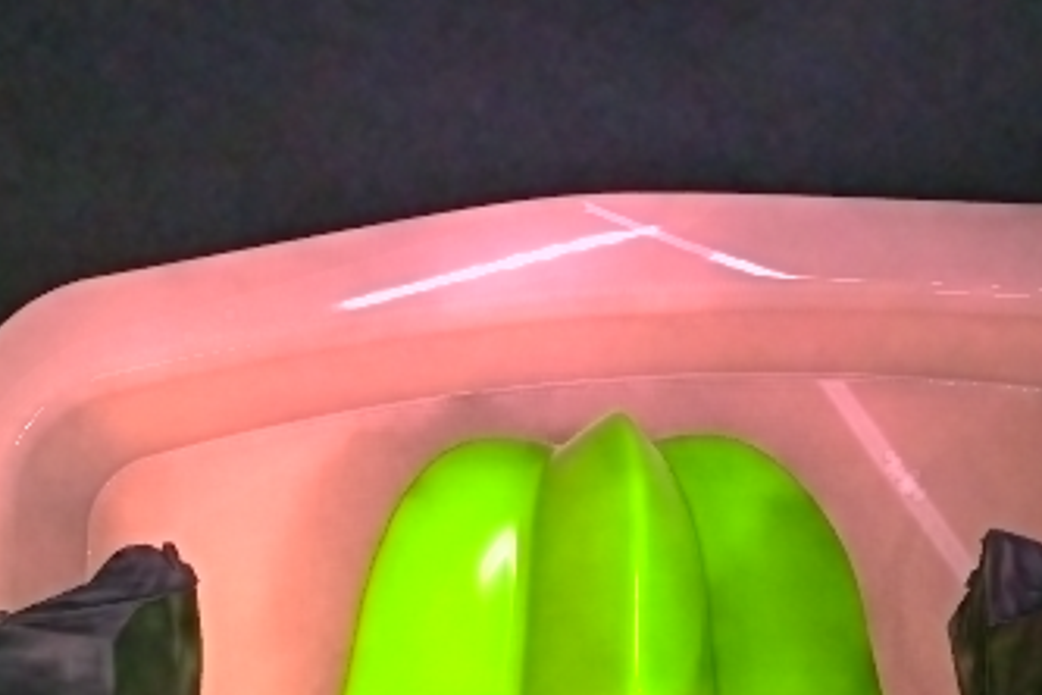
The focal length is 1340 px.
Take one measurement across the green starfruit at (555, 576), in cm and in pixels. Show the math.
True span ≈ 4.7 cm
Edge pixels: (370, 576), (857, 576)
Span in the image = 857 − 370 = 487 px
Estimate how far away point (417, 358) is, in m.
0.160
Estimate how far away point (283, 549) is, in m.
0.161
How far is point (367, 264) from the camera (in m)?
0.158
